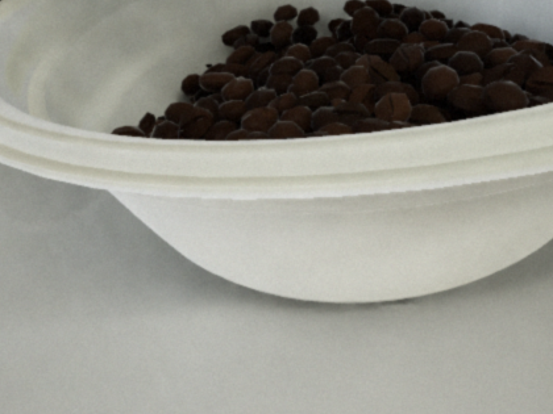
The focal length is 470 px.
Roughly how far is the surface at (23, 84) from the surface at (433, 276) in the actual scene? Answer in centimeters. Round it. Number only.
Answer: 8
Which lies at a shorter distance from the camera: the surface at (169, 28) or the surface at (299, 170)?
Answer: surface at (299, 170)
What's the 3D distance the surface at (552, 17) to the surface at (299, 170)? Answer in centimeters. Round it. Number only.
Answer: 12
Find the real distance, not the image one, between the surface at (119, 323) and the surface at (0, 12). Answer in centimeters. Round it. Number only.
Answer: 7
